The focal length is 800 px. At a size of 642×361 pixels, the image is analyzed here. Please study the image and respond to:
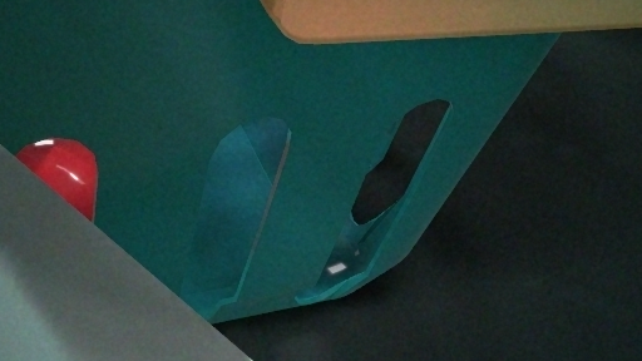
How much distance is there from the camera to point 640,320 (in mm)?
230

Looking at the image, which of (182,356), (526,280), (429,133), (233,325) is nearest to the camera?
(182,356)

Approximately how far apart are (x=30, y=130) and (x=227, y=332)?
10.1 centimetres

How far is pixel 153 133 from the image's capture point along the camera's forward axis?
12.0 centimetres

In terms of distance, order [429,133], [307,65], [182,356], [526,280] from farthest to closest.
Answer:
[429,133] → [526,280] → [307,65] → [182,356]

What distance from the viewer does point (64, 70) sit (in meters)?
0.104

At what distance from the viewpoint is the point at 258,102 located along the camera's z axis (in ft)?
0.403

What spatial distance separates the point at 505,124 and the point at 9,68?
220 millimetres

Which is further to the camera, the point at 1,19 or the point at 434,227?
the point at 434,227

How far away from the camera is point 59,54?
10.1 centimetres

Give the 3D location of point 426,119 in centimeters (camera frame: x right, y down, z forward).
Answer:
(3.8, -2.2, 28.5)

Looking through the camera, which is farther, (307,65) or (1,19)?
(307,65)

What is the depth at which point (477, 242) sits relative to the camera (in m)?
0.242

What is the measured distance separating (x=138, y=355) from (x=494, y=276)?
0.591ft

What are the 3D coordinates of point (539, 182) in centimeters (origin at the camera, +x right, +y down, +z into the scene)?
(7.4, 0.1, 27.0)

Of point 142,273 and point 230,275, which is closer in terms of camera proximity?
point 142,273

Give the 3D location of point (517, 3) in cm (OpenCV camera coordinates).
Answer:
(2.5, -2.2, 10.1)

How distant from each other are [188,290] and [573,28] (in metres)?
0.127

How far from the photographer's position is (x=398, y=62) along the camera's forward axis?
12.7 cm

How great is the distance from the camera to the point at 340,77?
0.125 meters

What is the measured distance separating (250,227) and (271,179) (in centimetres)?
2.2

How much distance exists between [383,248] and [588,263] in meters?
0.094

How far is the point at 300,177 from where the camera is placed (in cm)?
14.4
